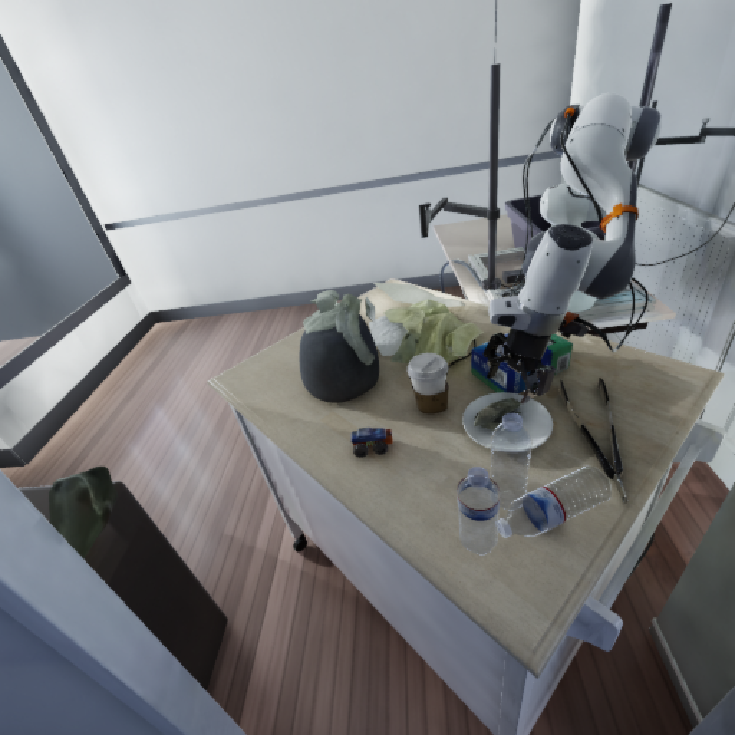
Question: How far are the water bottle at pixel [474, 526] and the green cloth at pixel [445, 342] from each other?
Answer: Around 582 millimetres.

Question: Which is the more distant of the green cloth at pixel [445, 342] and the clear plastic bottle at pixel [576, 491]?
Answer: The green cloth.

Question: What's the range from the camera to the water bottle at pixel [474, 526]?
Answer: Around 627 millimetres.

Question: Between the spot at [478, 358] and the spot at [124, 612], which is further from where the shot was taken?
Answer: The spot at [478, 358].

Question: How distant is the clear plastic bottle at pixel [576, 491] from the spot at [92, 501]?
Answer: Around 997 millimetres.

